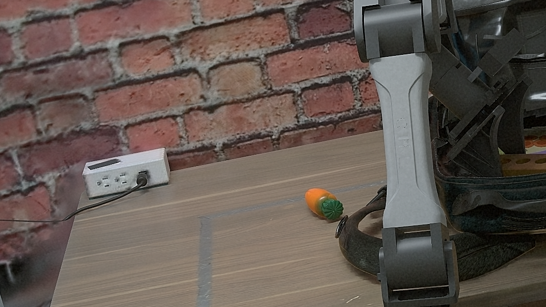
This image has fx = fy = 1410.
the surface at <299, 18> to the white power outlet box at <116, 178> dist (metres) = 0.40
the white power outlet box at <116, 178> distance from lens (metres) = 2.35
Euclidean the surface at <327, 195>–the toy carrot at <320, 205> (metres) = 0.02
3D dist the surface at <110, 208> to the surface at <154, 14> (metres) = 0.33
the surface at <22, 246>–the surface at <408, 213> distance (metres) = 1.04
camera-to-toy carrot at <320, 205> distance (metres) = 2.06
the surface at <22, 246> depth from viewpoint (metres) = 2.42
